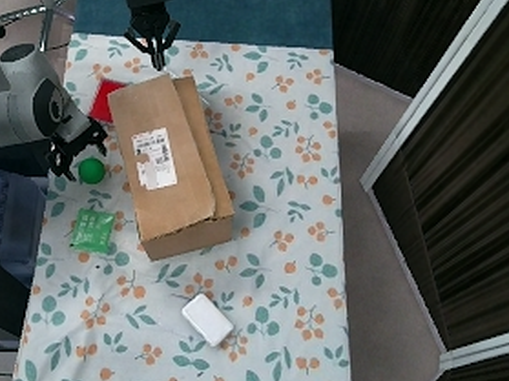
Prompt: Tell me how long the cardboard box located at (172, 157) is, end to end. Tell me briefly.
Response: around 15.2 inches

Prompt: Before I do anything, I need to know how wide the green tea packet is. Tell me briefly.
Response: The green tea packet: about 3.3 inches.

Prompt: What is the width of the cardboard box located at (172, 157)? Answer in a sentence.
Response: I'd say 7.6 inches.

